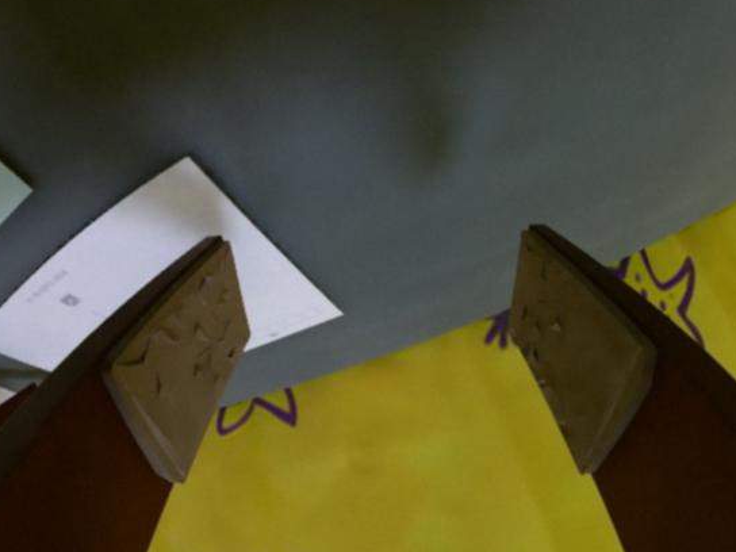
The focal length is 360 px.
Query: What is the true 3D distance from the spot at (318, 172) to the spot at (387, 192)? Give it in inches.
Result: 0.9
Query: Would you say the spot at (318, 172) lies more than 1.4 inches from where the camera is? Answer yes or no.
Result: Yes
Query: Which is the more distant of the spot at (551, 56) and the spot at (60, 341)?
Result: spot at (60, 341)
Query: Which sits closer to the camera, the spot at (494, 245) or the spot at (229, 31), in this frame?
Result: spot at (229, 31)
